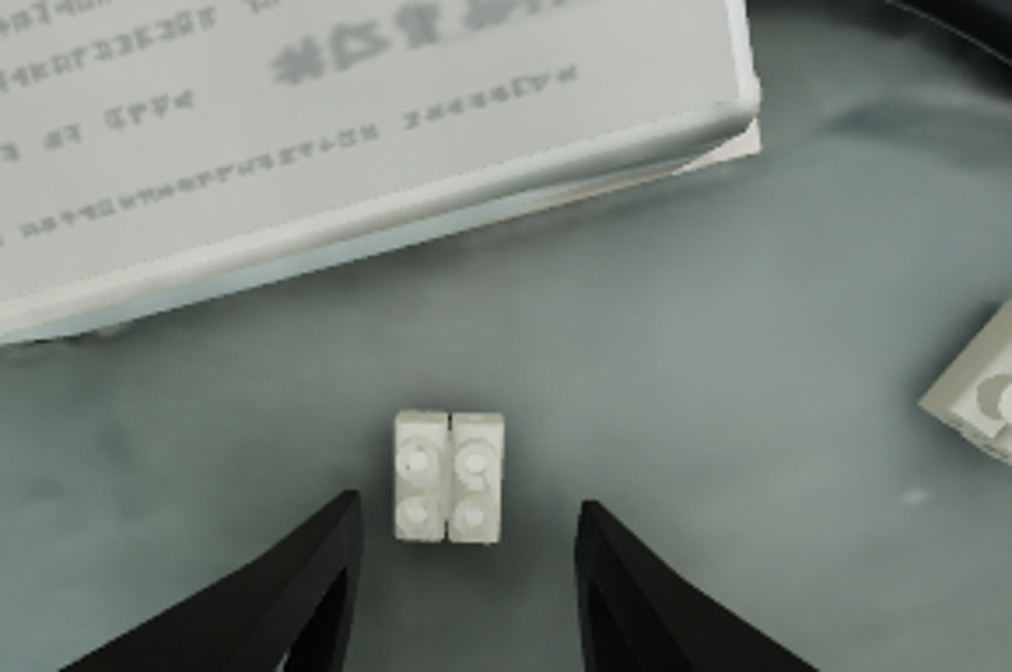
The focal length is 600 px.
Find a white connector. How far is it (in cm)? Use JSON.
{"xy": [460, 495], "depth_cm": 11.4}
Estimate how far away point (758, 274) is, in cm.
11.4
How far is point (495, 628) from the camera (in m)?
0.132
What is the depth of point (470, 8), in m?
0.073
